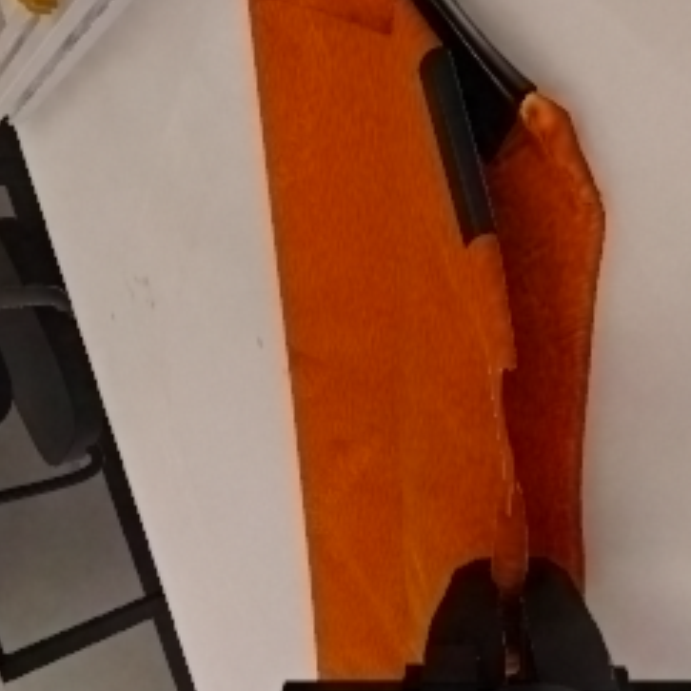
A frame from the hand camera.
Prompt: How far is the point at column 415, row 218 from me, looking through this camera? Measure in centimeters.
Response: ~20.1 cm

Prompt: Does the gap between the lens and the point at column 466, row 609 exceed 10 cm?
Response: yep

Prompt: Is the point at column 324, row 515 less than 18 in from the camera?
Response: yep

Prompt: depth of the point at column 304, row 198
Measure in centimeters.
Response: ~25.6 cm

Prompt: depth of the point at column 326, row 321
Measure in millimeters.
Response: ~261 mm

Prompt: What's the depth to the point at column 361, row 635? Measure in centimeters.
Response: ~28.7 cm

